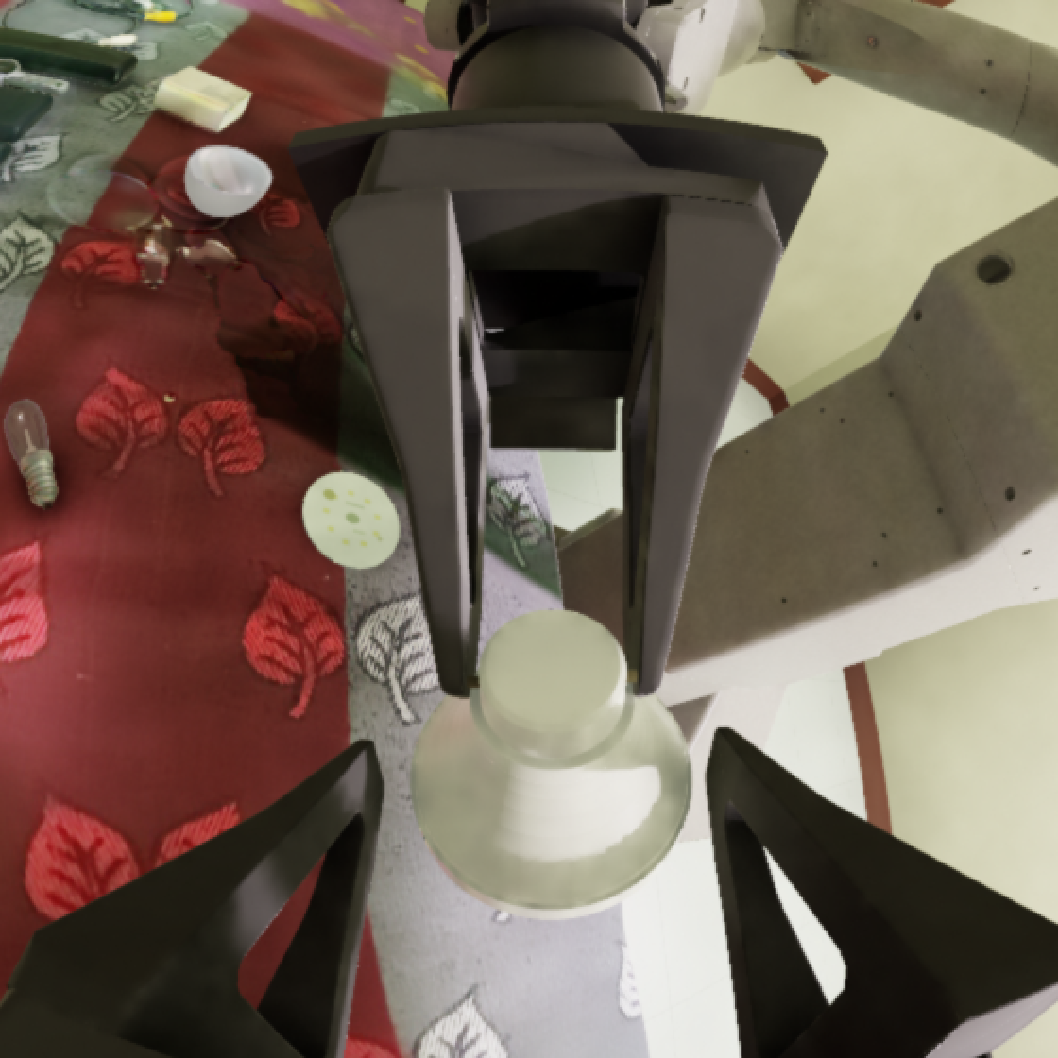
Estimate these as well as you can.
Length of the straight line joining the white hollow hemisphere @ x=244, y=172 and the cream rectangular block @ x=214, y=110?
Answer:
About 9.3 centimetres
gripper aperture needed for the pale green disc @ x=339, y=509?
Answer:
About 5.5 centimetres
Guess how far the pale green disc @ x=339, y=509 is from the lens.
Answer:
About 29.3 centimetres
